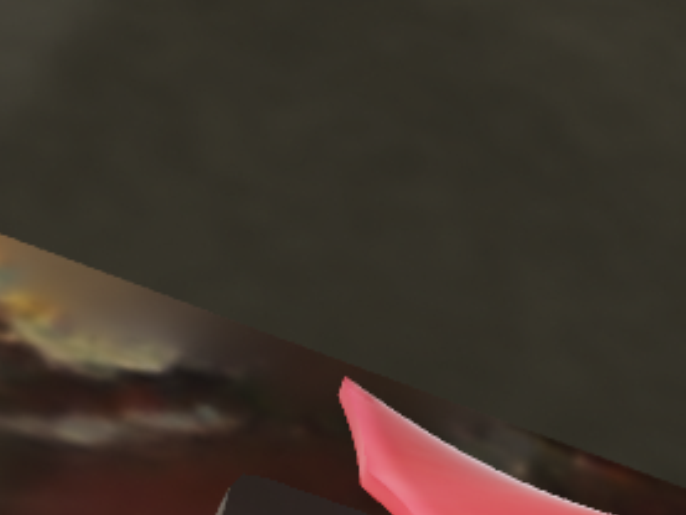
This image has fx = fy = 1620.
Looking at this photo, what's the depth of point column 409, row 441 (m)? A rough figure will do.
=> 0.32
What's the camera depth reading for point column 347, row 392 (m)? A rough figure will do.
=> 0.33
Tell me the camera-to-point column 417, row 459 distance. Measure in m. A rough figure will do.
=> 0.31
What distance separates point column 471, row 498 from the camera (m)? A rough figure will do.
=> 0.30
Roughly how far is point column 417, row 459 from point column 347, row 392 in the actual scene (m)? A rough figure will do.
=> 0.03
